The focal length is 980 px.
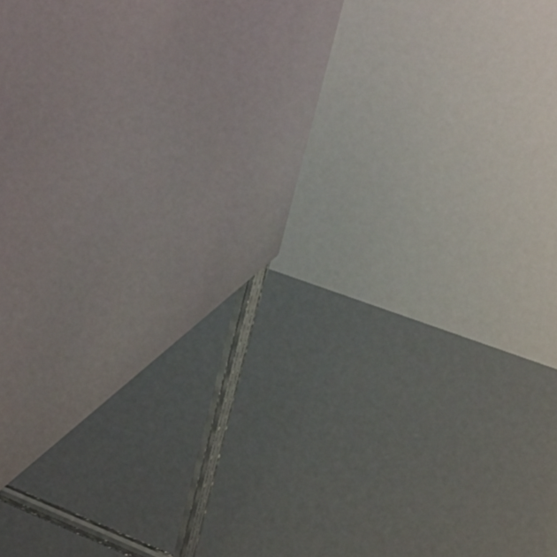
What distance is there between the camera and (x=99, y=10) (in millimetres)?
649

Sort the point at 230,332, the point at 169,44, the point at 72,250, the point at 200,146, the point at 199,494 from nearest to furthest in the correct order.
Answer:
the point at 72,250 → the point at 169,44 → the point at 200,146 → the point at 230,332 → the point at 199,494

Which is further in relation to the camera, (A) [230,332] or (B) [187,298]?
(A) [230,332]

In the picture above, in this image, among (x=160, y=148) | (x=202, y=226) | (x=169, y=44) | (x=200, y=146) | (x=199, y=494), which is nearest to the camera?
(x=169, y=44)

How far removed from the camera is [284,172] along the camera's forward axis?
50.19 inches

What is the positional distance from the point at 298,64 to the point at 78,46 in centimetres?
56.1

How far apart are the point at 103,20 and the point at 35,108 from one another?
0.293 ft

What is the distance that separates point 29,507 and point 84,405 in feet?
2.826

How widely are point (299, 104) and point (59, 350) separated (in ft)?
1.883

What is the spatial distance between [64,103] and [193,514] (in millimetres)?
1030

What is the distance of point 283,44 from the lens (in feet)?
3.542

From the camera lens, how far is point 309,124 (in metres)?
1.317

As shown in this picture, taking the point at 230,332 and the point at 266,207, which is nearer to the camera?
the point at 266,207

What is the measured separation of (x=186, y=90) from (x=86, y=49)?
20.3 cm

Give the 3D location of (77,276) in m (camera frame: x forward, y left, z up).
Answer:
(0.756, 0.155, 0.002)

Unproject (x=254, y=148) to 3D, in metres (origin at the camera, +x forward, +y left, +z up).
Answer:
(1.105, 0.027, 0.146)

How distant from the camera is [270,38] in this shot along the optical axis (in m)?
1.026

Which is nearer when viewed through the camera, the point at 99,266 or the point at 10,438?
the point at 10,438

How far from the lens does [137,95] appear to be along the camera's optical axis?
0.752 meters

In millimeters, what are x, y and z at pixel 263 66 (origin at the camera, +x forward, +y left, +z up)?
(1038, 15, 224)

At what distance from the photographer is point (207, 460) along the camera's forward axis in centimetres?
151.5

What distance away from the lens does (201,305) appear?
43.64 inches

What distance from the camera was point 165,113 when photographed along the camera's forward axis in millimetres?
819
